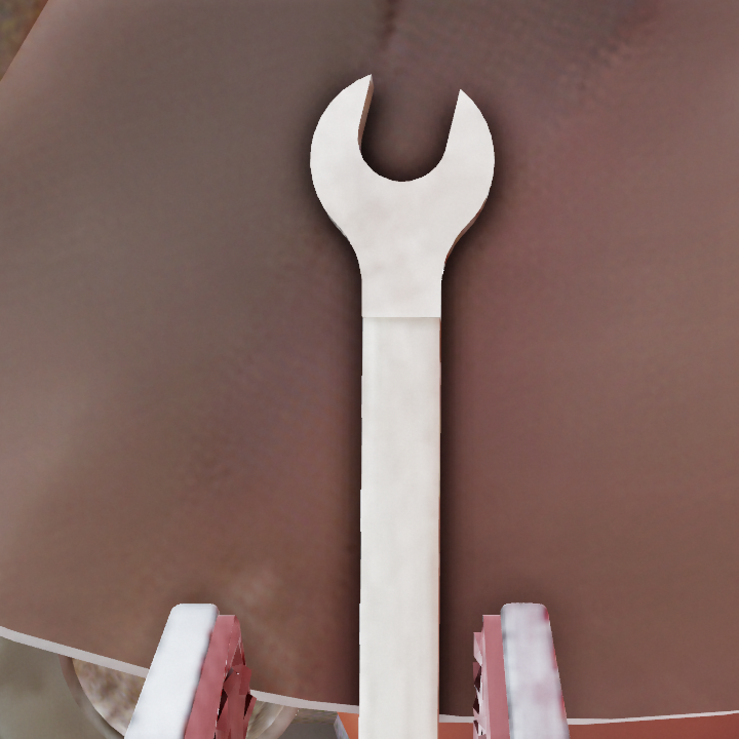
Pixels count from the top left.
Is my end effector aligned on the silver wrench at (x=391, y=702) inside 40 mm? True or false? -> true
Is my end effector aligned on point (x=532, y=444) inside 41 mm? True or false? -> true
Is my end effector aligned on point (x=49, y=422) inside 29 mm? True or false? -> false
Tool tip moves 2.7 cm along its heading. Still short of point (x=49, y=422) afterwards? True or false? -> true
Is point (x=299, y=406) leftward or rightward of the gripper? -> left
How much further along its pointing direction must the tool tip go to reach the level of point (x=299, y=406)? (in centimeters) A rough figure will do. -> 4 cm
